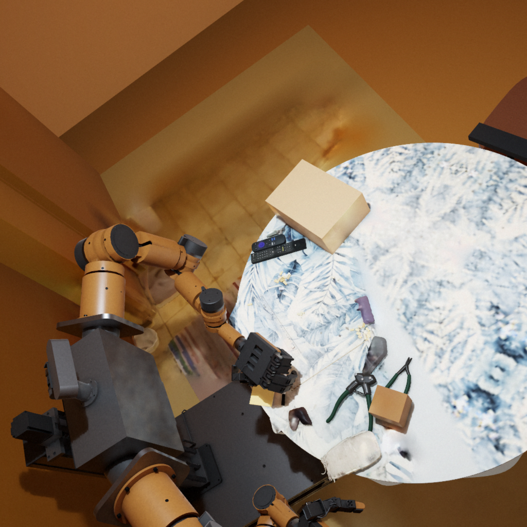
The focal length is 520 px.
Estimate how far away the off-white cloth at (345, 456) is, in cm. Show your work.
True size ≈ 17.9 cm
Endpoints: (324, 467), (377, 442)
Size in the image = √((377 - 324)² + (467 - 442)²) = 59 px
Distance = focal length × true size / size in the image = 520 × 17.9 / 59 = 157.8 cm
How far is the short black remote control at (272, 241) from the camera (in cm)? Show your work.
True size ≈ 14.1 cm
Endpoints: (251, 248), (285, 238)
Size in the image = √((285 - 251)² + (248 - 238)²) = 35 px
Distance = focal length × true size / size in the image = 520 × 14.1 / 35 = 209.5 cm
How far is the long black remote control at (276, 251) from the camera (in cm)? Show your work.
True size ≈ 22.5 cm
Endpoints: (251, 259), (306, 243)
Size in the image = √((306 - 251)² + (259 - 243)²) = 57 px
Distance = focal length × true size / size in the image = 520 × 22.5 / 57 = 205.3 cm
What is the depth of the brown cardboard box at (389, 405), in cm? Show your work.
True size ≈ 11.7 cm
Endpoints: (372, 400), (409, 412)
Size in the image = √((409 - 372)² + (412 - 400)²) = 39 px
Distance = focal length × true size / size in the image = 520 × 11.7 / 39 = 156.0 cm
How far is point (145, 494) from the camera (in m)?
1.212
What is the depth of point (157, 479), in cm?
124.9
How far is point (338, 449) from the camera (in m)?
1.534
